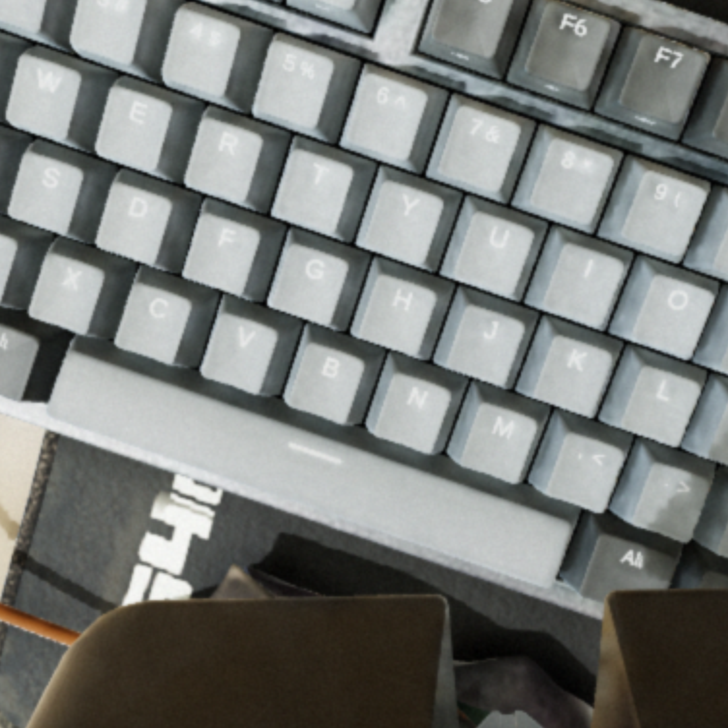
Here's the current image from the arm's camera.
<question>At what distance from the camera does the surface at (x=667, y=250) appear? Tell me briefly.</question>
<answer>Estimated at 6.9in.</answer>
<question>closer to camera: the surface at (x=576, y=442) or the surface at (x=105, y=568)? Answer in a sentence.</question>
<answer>I'd say the surface at (x=576, y=442).</answer>
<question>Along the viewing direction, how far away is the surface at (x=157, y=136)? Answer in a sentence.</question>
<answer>The depth is 7.4in.</answer>
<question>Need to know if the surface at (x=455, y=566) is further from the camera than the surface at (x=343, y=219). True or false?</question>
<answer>True.</answer>
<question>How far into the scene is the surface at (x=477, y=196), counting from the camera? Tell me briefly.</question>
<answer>Around 7.7in.</answer>
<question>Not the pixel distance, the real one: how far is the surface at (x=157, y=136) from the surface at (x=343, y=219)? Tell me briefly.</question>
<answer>Straight line: 1.6in.</answer>
